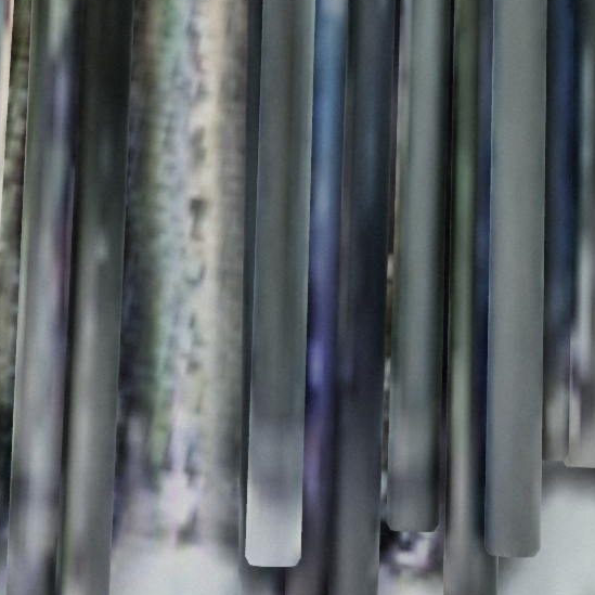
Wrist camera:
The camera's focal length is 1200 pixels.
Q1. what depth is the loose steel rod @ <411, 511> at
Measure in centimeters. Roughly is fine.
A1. 15

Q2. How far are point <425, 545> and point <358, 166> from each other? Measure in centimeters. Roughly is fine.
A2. 5

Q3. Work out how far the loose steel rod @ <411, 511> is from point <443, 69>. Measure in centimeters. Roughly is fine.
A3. 6

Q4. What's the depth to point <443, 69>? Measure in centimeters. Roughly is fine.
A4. 16

